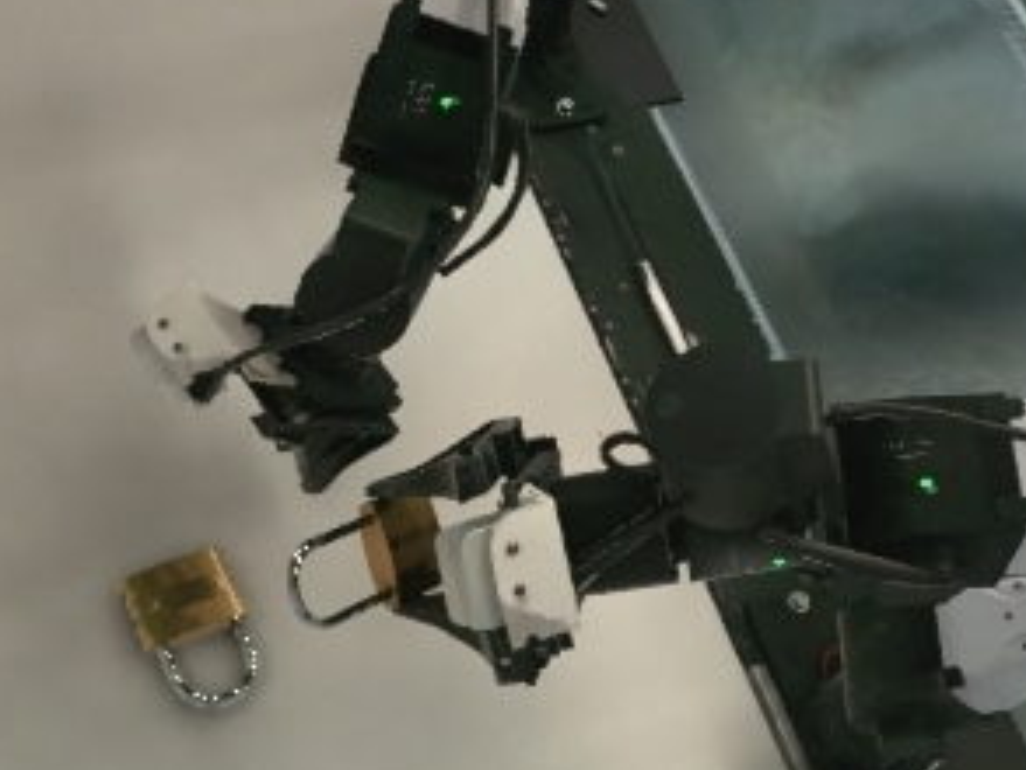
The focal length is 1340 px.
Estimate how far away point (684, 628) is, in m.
0.885
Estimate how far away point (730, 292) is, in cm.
100.6
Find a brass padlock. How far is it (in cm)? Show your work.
Position in the image: (162, 600)
Endpoints: (167, 560), (227, 703)
Size in pixels = √((227 − 167)² + (703 − 560)²) = 155 px
Real size ≈ 9.9 cm
Depth = focal length × real size ÷ size in pixels = 1340 × 9.9 ÷ 155 = 85.6 cm
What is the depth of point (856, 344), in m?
1.007
